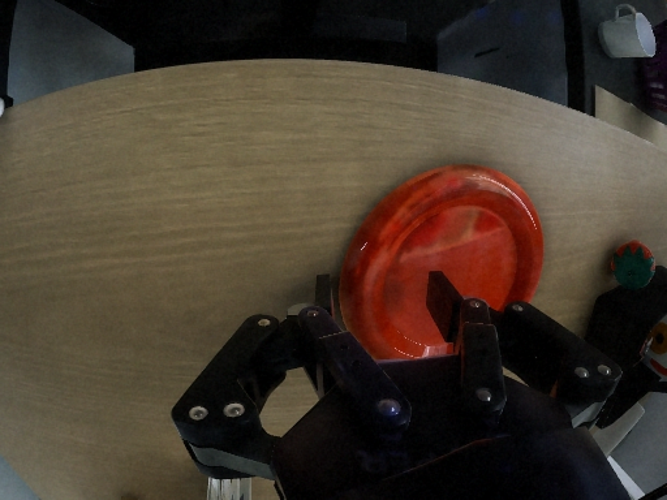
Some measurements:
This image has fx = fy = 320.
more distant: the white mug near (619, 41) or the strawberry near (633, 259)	the white mug
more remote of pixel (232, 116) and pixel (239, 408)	pixel (232, 116)
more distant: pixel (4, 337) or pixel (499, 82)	pixel (499, 82)
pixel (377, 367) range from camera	8 centimetres
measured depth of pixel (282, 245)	16 centimetres
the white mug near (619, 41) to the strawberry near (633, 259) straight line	38 centimetres
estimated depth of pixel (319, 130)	15 centimetres
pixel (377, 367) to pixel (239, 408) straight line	4 centimetres
